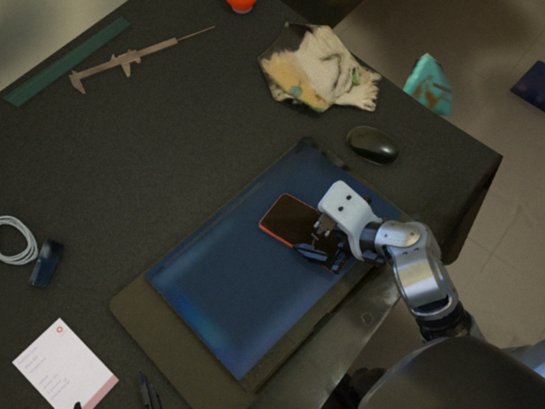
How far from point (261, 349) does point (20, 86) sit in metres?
0.70

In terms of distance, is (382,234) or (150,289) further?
(150,289)

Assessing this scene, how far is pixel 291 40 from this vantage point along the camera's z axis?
95.5 centimetres

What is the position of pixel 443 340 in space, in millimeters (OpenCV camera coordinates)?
(89, 71, 239)

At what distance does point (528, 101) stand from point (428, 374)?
1.87 metres

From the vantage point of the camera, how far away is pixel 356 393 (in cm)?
100.7

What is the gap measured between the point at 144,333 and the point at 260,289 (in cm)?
18.7

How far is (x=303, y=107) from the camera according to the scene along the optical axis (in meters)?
0.87

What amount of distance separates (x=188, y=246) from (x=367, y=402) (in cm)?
53.2

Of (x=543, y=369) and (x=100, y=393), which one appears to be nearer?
(x=543, y=369)

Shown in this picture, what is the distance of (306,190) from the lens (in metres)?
0.77

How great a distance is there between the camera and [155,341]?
68.5 centimetres

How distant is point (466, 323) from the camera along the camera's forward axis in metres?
0.54

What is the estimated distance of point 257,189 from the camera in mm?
774

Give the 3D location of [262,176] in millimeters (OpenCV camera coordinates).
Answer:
(-16, -49, 787)

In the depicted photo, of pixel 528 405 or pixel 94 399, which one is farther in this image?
pixel 94 399

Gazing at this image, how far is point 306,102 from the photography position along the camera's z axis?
87.4 cm
